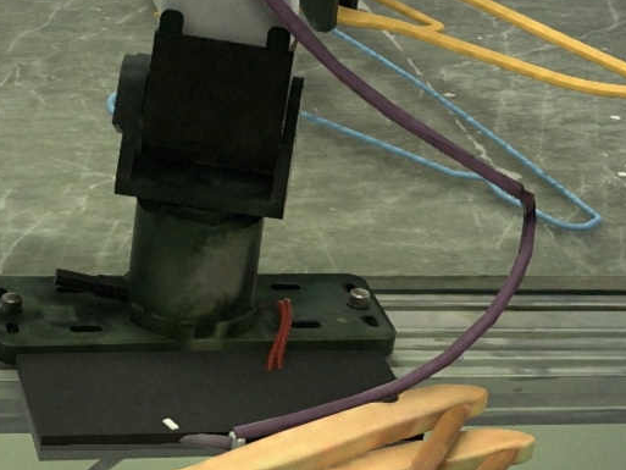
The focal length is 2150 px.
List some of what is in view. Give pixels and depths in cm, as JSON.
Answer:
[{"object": "mustard yellow hanger", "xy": [610, 62], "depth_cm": 127.2}, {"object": "blue hanger", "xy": [585, 226], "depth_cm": 125.8}]

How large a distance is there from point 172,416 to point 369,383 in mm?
107

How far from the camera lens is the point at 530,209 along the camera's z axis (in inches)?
40.69

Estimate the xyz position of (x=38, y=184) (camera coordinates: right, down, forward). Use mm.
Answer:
(-155, -28, 1212)

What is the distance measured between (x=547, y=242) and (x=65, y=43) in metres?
0.367

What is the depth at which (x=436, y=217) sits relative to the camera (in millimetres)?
1249

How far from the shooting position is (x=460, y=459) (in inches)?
38.33

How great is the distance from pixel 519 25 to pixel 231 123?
36.2 cm

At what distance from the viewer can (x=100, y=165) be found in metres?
1.248

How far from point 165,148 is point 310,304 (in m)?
0.120

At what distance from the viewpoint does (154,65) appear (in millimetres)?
1009

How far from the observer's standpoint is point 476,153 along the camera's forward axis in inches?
52.96

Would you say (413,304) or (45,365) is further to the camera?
(413,304)

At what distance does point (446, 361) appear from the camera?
1000mm

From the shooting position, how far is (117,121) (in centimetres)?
102.6

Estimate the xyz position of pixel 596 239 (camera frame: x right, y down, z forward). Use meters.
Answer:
(0.165, 0.003, 1.254)

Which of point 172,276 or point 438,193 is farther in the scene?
point 438,193

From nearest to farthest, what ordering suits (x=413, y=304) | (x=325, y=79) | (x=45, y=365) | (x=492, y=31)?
(x=45, y=365) < (x=413, y=304) < (x=325, y=79) < (x=492, y=31)
